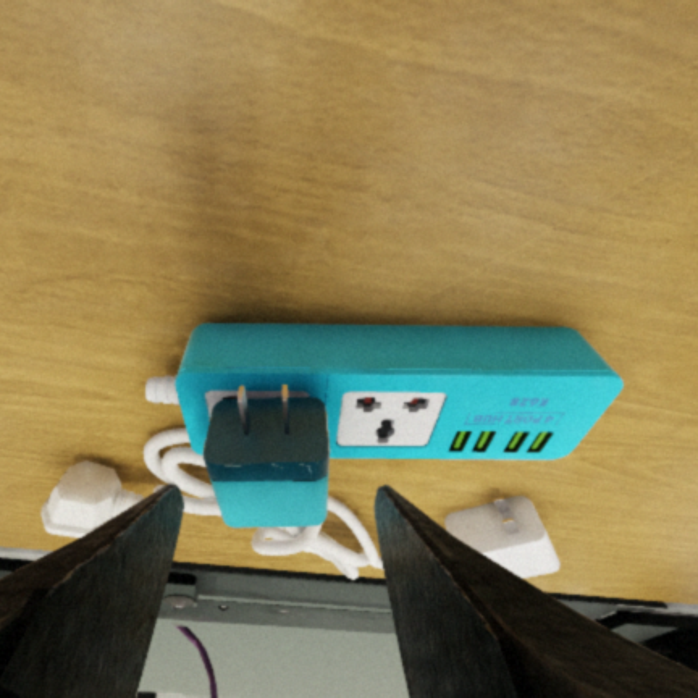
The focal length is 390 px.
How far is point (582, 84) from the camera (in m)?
0.102
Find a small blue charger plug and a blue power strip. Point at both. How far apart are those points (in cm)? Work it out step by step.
Small blue charger plug: pixel (241, 458), depth ≈ 11.3 cm
Blue power strip: pixel (483, 412), depth ≈ 14.1 cm
Difference across the image ≈ 8.5 cm
Depth difference = 14.1 - 11.3 = 2.8 cm
Distance = √(difference across the image² + depth difference²) = √(8.5² + 2.8²) = 8.9 cm
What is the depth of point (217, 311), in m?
0.149
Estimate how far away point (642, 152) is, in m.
0.113
